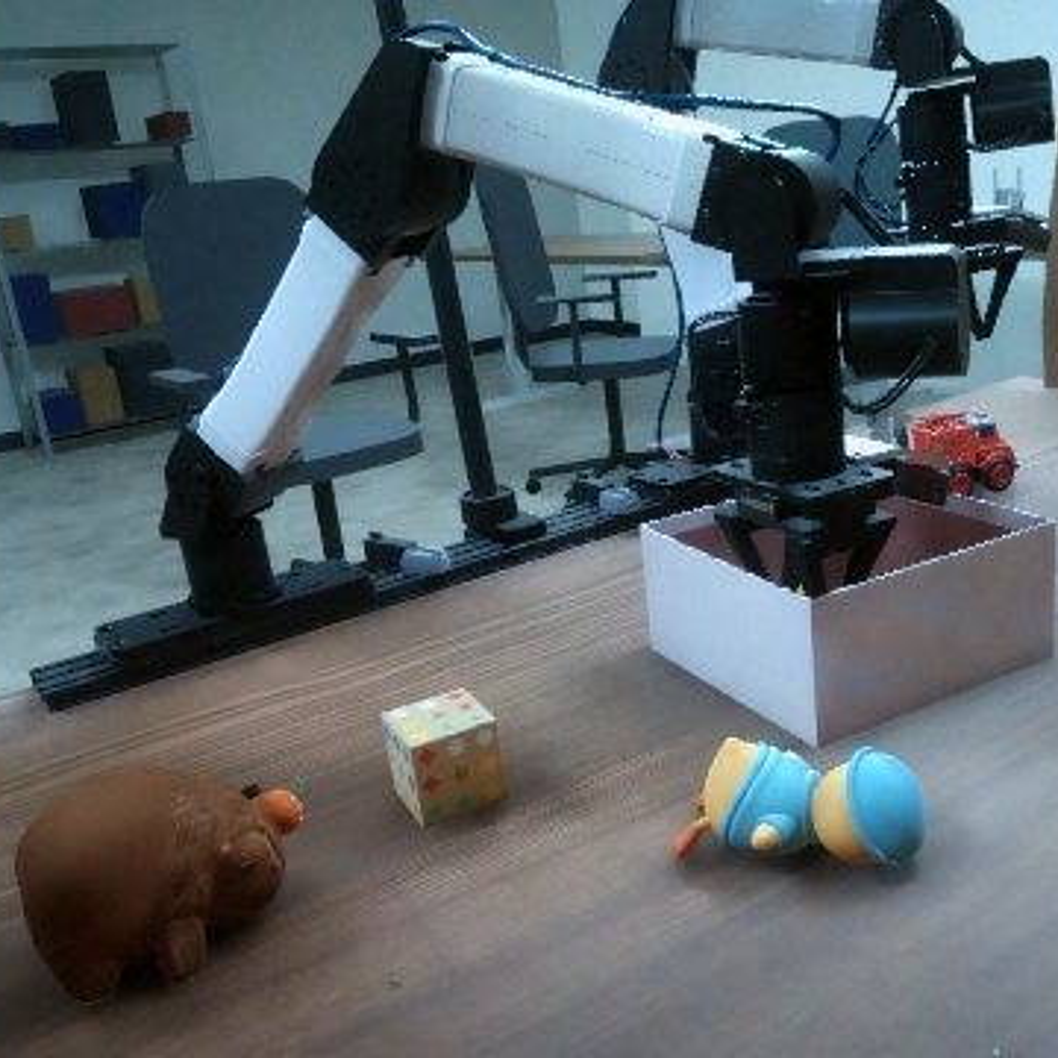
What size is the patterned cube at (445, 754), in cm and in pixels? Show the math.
Real span ≈ 6.5 cm
Edges: (428, 699), (464, 813)
Span in pixels = sqrt((464 - 428)^2 + (813 - 699)^2) = 120 px
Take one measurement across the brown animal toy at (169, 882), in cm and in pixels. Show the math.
Real span ≈ 9.8 cm
Edges: (142, 764), (191, 977)
Span in pixels = sqrt((191 - 142)^2 + (977 - 764)^2) = 219 px
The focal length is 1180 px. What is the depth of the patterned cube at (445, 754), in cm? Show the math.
Distance from the camera = focal length * real span / span in pixels = 1180 * 6.5 / 120 = 63.9 cm
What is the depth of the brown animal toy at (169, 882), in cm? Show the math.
Distance from the camera = focal length * real span / span in pixels = 1180 * 9.8 / 219 = 52.8 cm
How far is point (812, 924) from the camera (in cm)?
51.9
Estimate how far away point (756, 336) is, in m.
0.66
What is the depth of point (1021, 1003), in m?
0.46
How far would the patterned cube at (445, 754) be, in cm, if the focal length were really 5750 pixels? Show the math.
Distance from the camera = focal length * real span / span in pixels = 5750 * 6.5 / 120 = 311.5 cm
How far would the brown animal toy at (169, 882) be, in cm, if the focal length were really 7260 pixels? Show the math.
Distance from the camera = focal length * real span / span in pixels = 7260 * 9.8 / 219 = 324.9 cm
